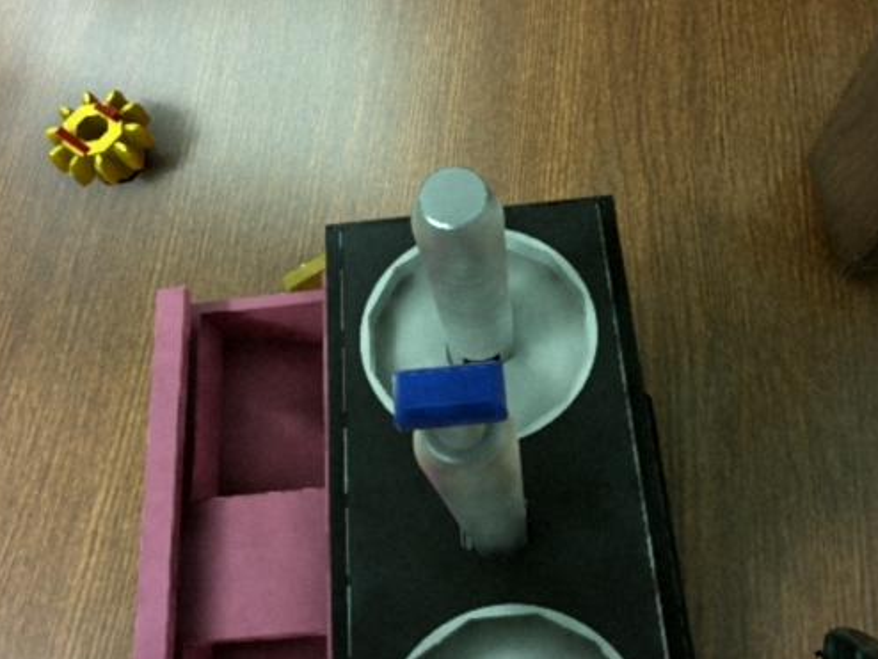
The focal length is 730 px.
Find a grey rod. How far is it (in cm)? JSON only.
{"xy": [480, 267], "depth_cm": 9.6}
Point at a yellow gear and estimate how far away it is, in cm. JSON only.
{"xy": [112, 123], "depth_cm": 27.9}
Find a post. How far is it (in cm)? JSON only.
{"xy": [477, 446], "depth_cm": 6.5}
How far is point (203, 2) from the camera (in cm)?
32.3
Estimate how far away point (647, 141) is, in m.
0.288
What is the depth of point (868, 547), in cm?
23.4
